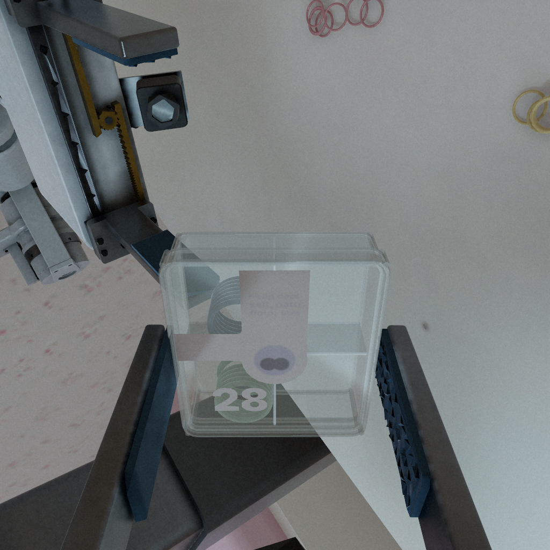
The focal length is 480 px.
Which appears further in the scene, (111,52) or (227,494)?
(227,494)

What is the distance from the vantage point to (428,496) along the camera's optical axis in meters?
0.112

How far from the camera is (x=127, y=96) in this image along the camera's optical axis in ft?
0.872

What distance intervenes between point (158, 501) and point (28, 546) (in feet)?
0.409

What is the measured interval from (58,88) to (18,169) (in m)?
0.332

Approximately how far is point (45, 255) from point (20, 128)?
32.5cm

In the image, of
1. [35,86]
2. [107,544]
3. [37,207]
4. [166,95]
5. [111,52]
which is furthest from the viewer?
[37,207]

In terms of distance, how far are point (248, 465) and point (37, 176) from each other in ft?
1.330

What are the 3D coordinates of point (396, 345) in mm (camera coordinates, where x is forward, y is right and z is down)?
(145, 37, 21)

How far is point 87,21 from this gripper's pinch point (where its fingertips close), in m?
0.128

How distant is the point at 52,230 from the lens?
587 millimetres

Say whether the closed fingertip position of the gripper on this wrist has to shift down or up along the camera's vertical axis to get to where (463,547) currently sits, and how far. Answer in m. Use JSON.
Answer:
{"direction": "down", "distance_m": 0.030}

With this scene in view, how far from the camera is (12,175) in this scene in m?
0.517

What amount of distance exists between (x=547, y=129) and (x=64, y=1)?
26.3cm

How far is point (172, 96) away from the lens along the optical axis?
254 millimetres

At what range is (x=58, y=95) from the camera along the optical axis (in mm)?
232

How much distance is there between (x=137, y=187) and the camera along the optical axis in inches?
10.86

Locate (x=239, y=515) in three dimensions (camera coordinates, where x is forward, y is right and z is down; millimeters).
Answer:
(556, -41, 280)

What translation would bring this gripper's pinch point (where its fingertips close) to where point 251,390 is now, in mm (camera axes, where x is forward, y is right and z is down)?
(1, -8, 14)

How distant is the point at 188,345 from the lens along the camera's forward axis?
149mm

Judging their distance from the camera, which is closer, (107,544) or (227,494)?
(107,544)

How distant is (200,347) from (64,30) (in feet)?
0.437

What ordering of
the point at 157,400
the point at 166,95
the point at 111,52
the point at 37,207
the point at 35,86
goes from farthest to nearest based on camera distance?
the point at 37,207 > the point at 166,95 > the point at 35,86 > the point at 111,52 > the point at 157,400

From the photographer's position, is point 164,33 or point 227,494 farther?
point 227,494

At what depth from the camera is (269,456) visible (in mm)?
585

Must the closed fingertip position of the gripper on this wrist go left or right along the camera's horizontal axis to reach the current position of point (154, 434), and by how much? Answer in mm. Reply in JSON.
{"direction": "left", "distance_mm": 33}

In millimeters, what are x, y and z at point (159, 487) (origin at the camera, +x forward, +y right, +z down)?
(526, -127, 233)
